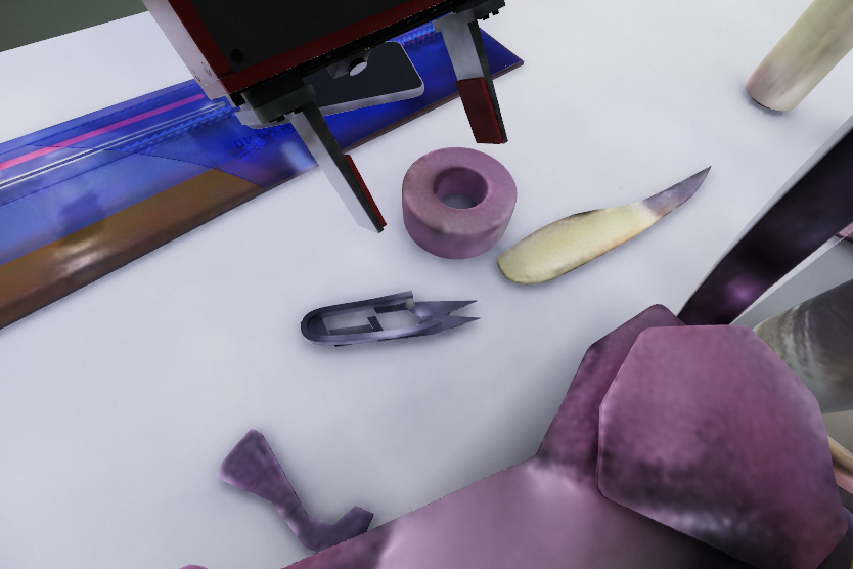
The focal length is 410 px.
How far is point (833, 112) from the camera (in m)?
0.45
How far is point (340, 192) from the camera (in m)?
0.21
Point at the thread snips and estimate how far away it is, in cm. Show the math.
Position in the image: (430, 326)
Opposite edges: (300, 328), (462, 307)
Size in the image = sqrt((462 - 300)^2 + (328 - 307)^2) = 163 px
True size: about 10.1 cm
Distance from the camera = focal length * true size / size in the image = 410 * 10.1 / 163 = 25.4 cm
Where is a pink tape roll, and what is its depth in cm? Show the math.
Position in the image: (498, 201)
Opposite edges: (401, 203), (515, 203)
Size in the image = 515 - 401 = 114 px
True size: about 7.9 cm
Distance from the camera = focal length * true size / size in the image = 410 * 7.9 / 114 = 28.4 cm
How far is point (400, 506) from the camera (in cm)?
21.4
